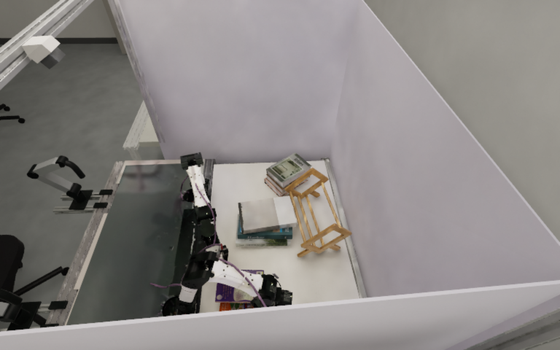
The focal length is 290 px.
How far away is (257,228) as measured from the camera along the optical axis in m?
1.39

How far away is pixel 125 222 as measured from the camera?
1514 mm

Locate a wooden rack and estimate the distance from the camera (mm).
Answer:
[332,245], 1389 mm

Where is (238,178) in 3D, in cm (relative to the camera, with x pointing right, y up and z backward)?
(-24.8, -2.0, -175.1)

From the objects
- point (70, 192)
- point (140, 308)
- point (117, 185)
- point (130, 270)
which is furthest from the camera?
point (117, 185)

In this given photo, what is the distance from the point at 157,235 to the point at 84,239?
1.180 ft

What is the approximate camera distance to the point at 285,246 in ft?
4.77

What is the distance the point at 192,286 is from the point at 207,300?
376 millimetres

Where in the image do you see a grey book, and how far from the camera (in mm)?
(291, 167), 1666 mm

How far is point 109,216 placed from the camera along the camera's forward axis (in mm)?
1534

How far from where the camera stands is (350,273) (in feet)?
4.48

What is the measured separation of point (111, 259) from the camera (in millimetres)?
1379

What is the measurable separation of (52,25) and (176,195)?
3.291ft

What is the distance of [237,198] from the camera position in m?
1.65

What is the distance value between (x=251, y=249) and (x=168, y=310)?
441 mm

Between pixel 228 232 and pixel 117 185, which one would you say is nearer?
pixel 228 232

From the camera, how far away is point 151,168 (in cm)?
177.2

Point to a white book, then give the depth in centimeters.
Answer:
(269, 241), 142.6 centimeters

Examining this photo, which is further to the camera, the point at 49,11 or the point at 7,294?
the point at 7,294

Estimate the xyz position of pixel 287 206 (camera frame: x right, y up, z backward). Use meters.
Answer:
(0.039, -0.161, -1.481)
